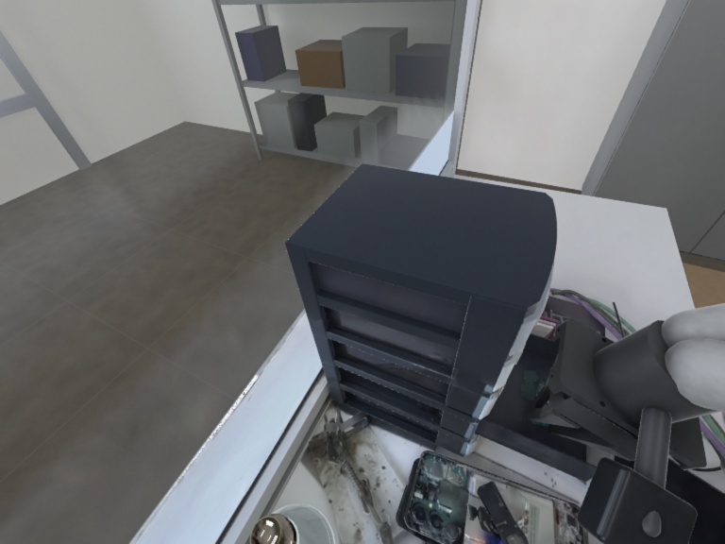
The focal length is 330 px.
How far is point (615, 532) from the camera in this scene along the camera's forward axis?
0.17 meters

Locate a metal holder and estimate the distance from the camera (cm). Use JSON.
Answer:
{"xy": [374, 483], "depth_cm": 34.5}

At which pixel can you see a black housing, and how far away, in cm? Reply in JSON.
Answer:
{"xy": [406, 493], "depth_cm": 33.6}

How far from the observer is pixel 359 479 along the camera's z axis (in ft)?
1.11

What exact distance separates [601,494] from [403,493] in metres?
0.20

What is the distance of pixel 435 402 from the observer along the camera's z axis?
0.30 m

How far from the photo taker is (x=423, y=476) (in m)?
0.34

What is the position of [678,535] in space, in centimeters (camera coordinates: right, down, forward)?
(16.5, 13.8, 17.1)

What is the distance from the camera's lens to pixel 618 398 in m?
0.22

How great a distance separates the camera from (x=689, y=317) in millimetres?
200

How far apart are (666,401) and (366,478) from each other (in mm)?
273

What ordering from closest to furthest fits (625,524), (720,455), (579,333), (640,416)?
(625,524), (640,416), (579,333), (720,455)

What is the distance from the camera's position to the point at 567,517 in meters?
0.31

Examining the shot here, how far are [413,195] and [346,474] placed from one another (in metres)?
0.30

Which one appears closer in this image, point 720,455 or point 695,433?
point 695,433

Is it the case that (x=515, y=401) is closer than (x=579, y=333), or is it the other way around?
(x=579, y=333)

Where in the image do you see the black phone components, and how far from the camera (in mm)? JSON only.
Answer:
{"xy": [491, 523], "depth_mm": 308}

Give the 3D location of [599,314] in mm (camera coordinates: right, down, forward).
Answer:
(328, 59, 454)

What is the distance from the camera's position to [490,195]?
0.26m
